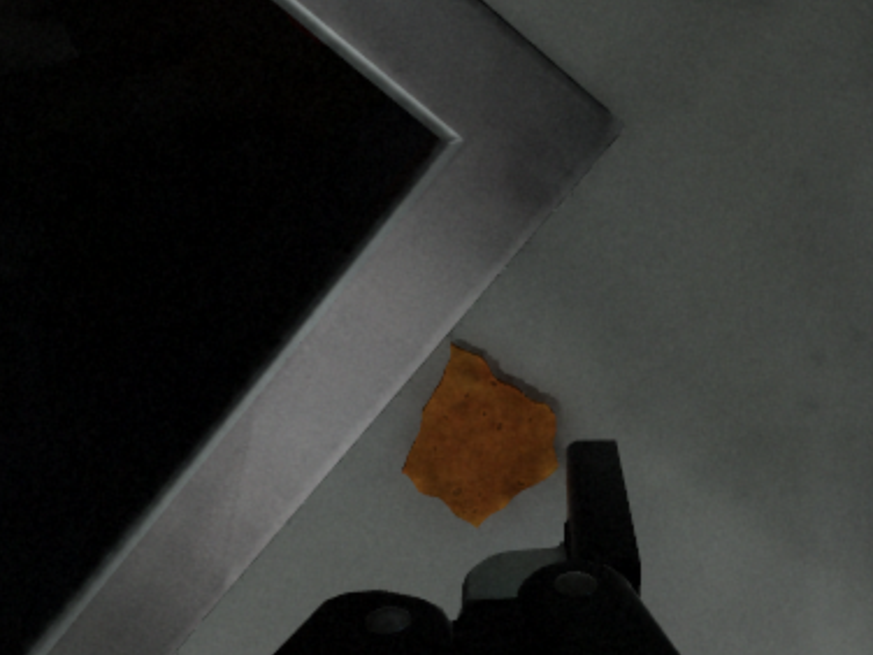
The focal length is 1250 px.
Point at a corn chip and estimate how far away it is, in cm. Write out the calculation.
Pixel: (470, 416)
Endpoints: (423, 406), (540, 482)
Span in the image = √((540 − 423)² + (482 − 406)²) = 140 px
True span ≈ 2.2 cm
Depth = focal length × true span ÷ span in the image = 1250 × 2.2 ÷ 140 = 19.6 cm
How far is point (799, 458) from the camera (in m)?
0.199
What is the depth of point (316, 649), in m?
0.114
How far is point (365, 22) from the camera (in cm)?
17.1
